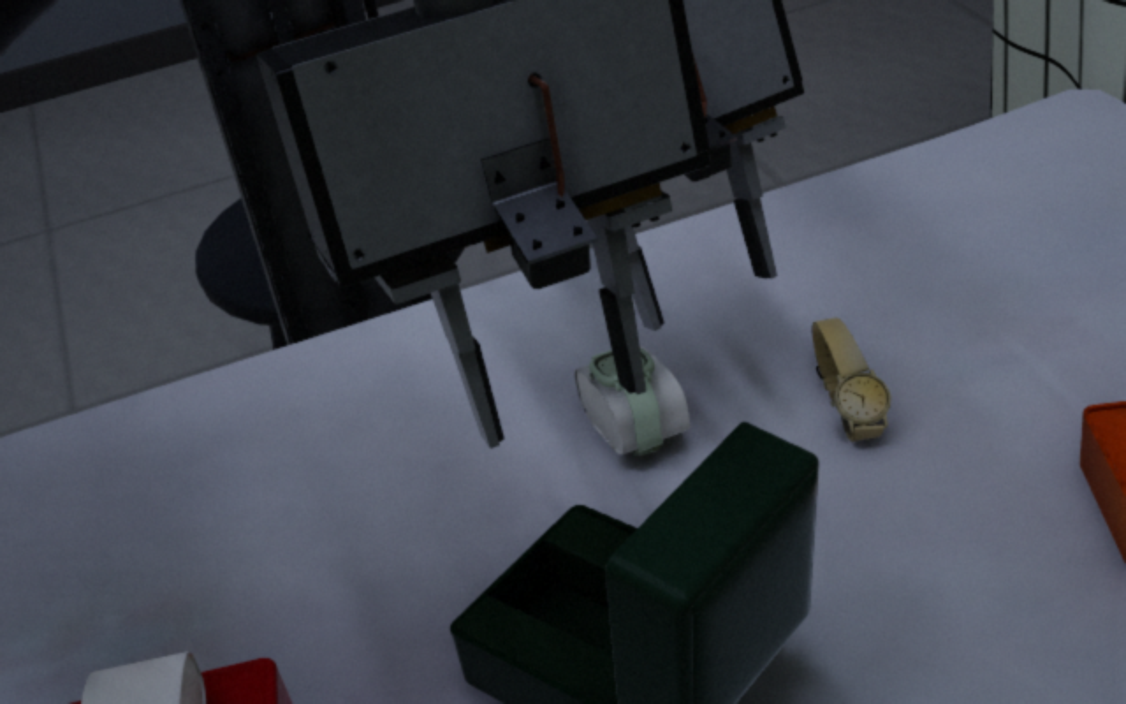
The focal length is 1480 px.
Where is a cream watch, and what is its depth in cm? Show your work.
Position in the image: (848, 391)
Endpoints: (819, 320), (880, 436)
Apparent size = sqrt((880 - 819)^2 + (436 - 320)^2) = 131 px
True size ≈ 7.9 cm
Depth = focal length * true size / apparent size = 1480 * 7.9 / 131 = 89.3 cm
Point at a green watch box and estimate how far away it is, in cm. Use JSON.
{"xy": [687, 583], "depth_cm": 58.0}
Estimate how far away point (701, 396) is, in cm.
89.5
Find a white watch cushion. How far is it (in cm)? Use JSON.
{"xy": [604, 407], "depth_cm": 84.8}
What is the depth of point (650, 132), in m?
0.564
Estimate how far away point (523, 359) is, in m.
0.951
